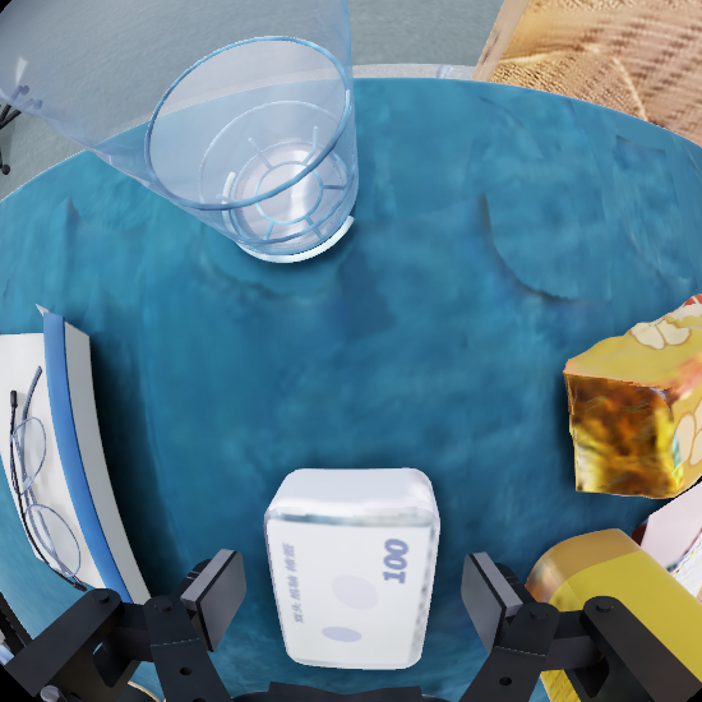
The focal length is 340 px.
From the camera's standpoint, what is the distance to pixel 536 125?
10.5cm

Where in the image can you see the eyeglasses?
(23,455)

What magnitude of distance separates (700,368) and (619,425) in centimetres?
3.1

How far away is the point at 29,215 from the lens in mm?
119

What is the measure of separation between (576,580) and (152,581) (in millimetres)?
204

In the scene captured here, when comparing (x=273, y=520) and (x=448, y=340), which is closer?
(x=273, y=520)

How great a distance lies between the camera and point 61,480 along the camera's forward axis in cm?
12.6

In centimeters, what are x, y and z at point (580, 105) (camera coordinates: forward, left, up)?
(10.2, -10.9, 11.7)

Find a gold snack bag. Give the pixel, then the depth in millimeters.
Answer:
(663, 398), 61 millimeters

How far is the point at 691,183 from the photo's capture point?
0.330ft

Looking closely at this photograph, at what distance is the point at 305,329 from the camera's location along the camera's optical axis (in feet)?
0.38

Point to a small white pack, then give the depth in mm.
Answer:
(370, 569), 91 mm

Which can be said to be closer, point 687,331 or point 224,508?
point 687,331

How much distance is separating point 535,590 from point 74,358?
0.731ft

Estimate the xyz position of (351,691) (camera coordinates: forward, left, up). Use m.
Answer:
(0.133, 0.002, -0.213)

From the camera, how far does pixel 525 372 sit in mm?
114

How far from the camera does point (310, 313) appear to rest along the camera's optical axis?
0.12 metres

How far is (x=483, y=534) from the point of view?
0.393 feet

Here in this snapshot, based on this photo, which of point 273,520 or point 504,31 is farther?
point 504,31
